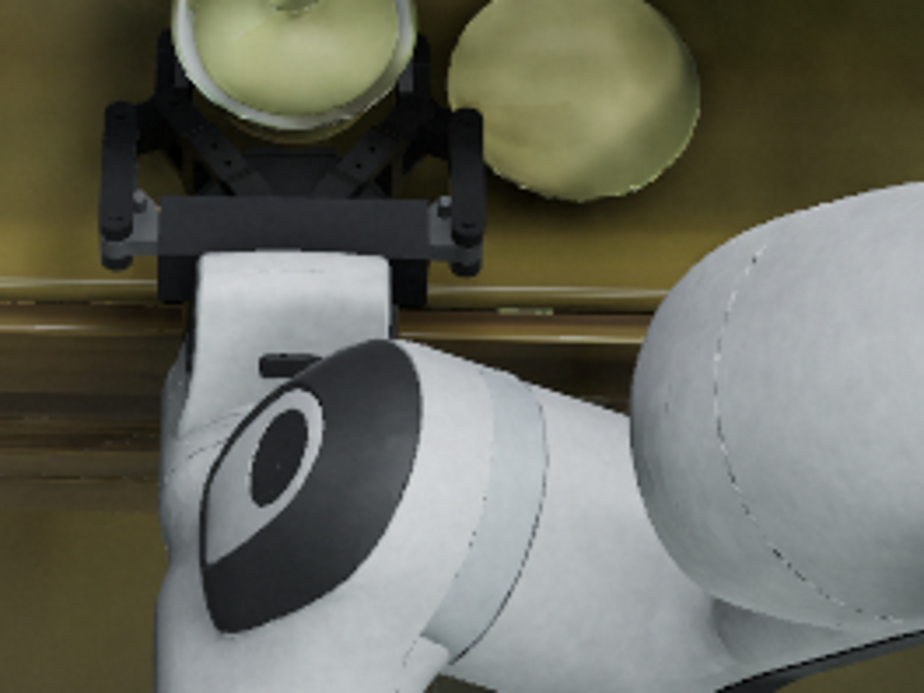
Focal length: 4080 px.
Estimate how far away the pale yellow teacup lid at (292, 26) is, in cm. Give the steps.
True size ≈ 7.5 cm
Endpoints: (192, 26), (399, 26)
Size in pixels = 399 − 192 = 207 px
Depth = focal length × true size / size in pixels = 4080 × 7.5 / 207 = 147.8 cm
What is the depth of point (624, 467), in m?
1.269
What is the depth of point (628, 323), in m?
1.538
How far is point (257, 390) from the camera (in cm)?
134.9
